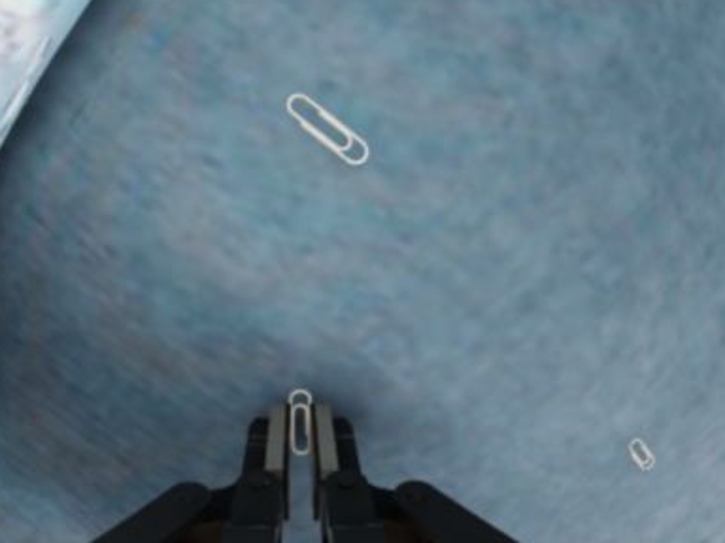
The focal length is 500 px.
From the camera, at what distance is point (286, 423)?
152 mm

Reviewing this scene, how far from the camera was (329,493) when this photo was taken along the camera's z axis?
122mm

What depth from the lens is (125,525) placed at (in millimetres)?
101

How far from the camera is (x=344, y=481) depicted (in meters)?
0.125

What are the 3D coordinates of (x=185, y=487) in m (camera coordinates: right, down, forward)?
(-0.044, 0.057, 0.116)

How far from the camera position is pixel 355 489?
12.4cm

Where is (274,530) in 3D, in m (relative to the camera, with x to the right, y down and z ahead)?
(-0.018, 0.060, 0.102)

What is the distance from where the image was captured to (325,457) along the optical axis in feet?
0.451

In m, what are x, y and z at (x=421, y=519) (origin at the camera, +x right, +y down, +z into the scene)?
(0.016, 0.062, 0.114)

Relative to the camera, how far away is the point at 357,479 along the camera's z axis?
0.419ft

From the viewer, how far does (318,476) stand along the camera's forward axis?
0.133 metres

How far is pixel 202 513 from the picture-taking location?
0.366 feet
